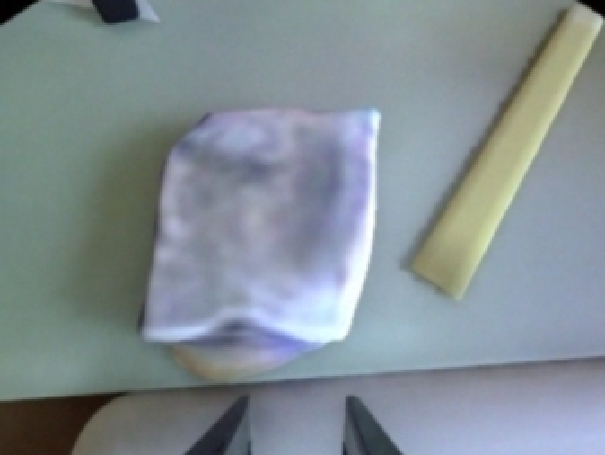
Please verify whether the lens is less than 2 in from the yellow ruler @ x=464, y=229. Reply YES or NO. NO
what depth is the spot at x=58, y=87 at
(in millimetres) About 209 mm
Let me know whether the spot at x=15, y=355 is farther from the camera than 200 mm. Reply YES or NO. NO
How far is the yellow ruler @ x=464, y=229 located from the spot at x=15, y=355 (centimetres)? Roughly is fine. About 22 cm
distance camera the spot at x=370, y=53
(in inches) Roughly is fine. About 8 in
